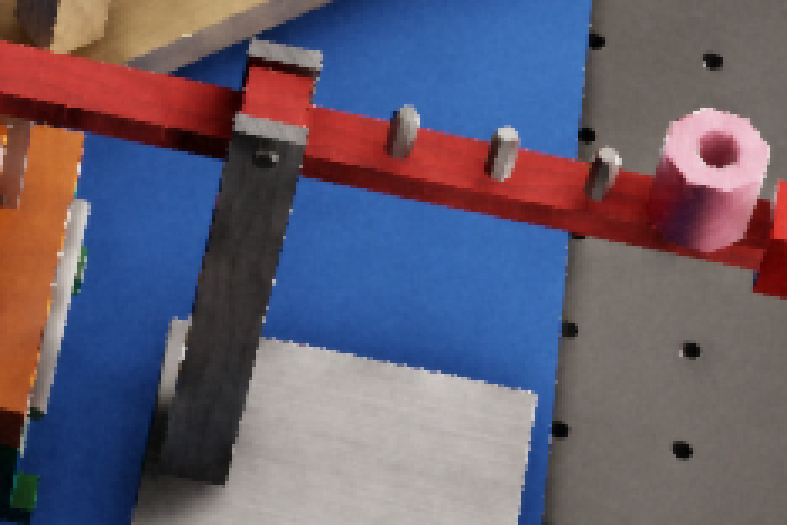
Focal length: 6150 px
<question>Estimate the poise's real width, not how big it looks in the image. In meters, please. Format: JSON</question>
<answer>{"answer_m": 0.02}</answer>
